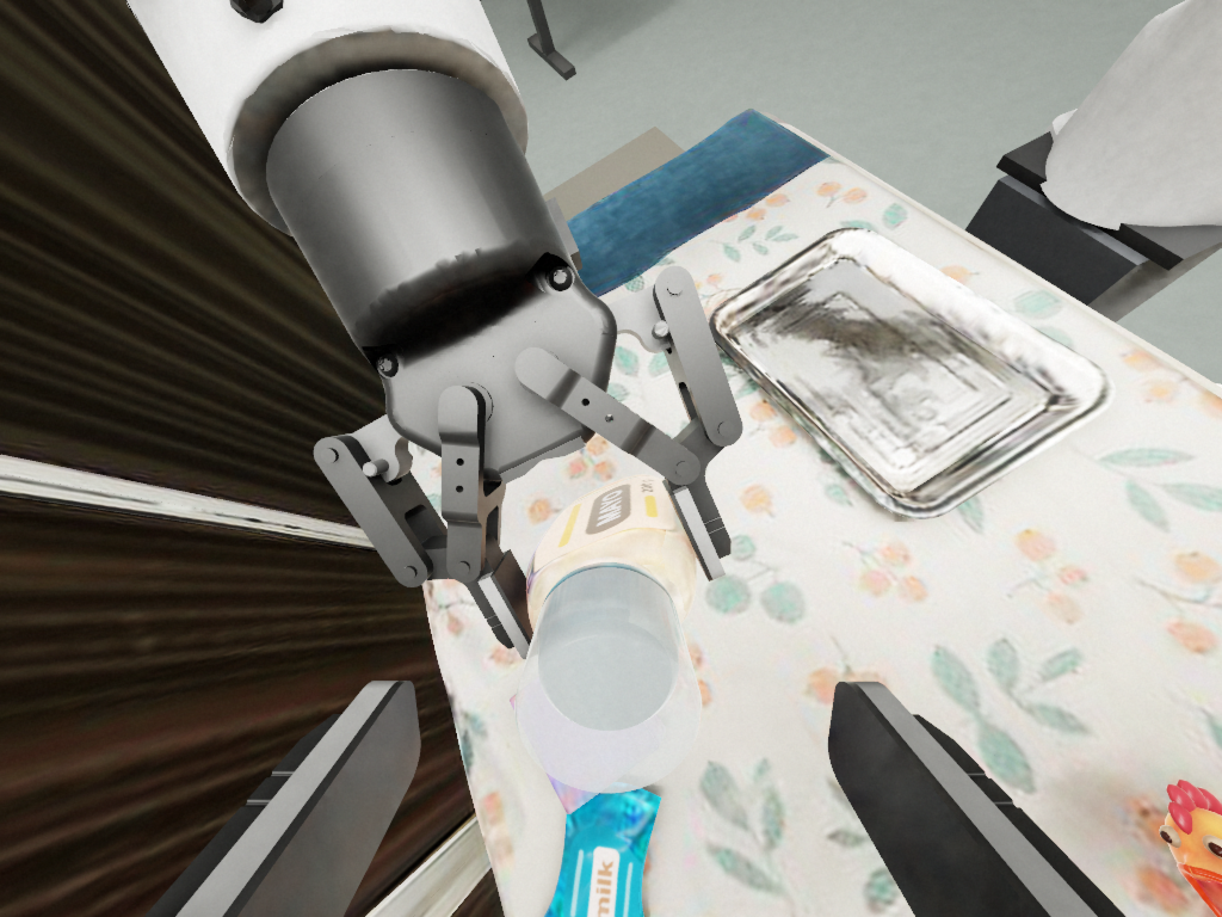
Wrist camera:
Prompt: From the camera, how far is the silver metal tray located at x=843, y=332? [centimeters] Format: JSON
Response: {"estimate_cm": 34.3}

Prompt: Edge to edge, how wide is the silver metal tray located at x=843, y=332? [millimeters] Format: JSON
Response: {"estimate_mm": 258}

